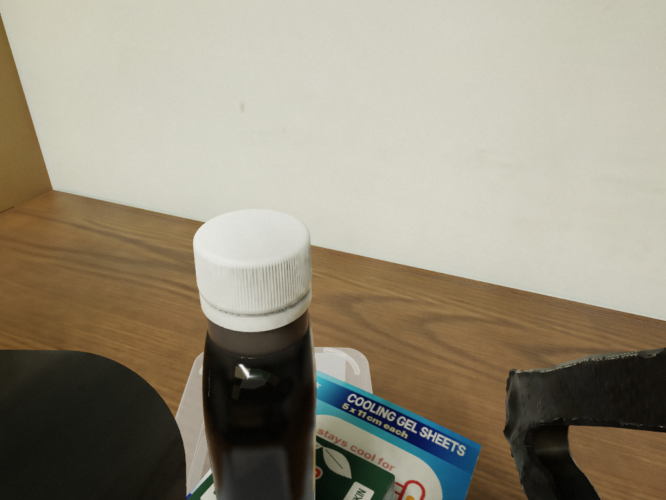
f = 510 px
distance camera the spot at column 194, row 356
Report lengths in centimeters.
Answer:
47.2
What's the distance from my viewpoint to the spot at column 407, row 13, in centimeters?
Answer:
48.1
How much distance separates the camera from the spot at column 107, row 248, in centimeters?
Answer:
63.8
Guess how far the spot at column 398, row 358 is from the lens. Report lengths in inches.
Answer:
18.7
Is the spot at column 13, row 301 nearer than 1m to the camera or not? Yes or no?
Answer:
Yes
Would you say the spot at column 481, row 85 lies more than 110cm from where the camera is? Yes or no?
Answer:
No
